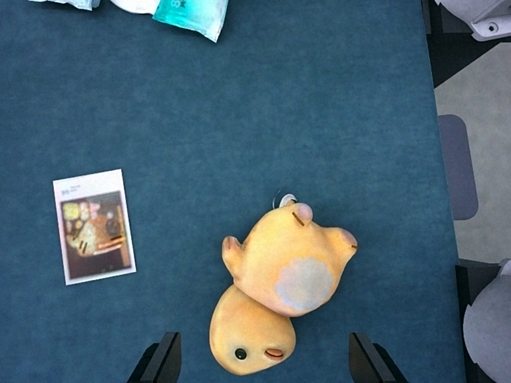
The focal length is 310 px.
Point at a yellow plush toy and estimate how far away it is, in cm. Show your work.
Pixel: (242, 324)
Opposite edges: (216, 360), (312, 214)
Size in pixels = √((312 - 216)² + (360 - 214)²) = 175 px
Real size ≈ 19.2 cm
Distance = focal length × real size / size in pixels = 310 × 19.2 / 175 = 34.0 cm
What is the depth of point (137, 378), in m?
0.125
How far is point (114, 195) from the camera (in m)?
0.419
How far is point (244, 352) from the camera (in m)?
0.323
